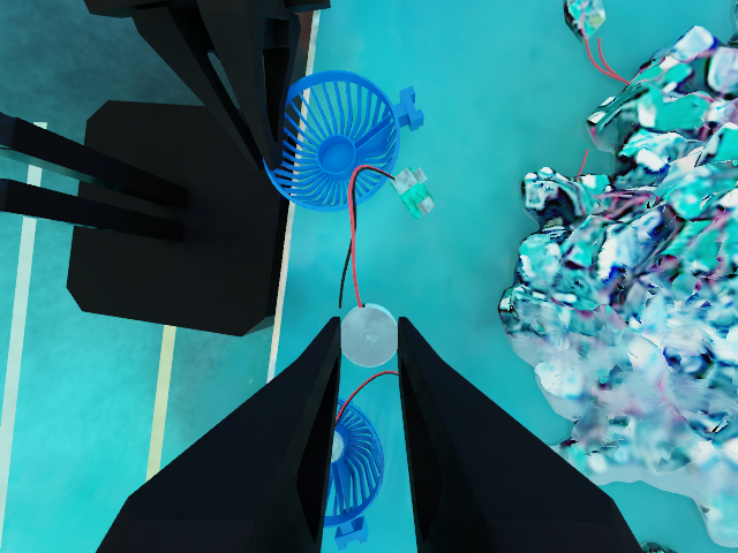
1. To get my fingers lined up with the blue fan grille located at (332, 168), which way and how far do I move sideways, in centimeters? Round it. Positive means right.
-3
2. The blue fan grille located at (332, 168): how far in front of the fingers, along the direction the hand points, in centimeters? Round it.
13
